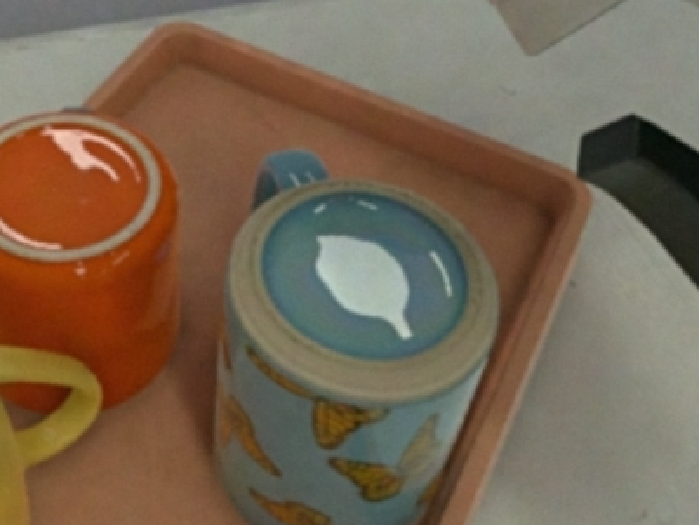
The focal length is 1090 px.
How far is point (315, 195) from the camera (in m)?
0.353
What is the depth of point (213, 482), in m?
0.406
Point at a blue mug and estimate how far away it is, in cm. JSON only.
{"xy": [397, 287], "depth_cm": 33.4}
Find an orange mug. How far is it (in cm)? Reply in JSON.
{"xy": [63, 254], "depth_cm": 36.7}
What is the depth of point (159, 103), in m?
0.542
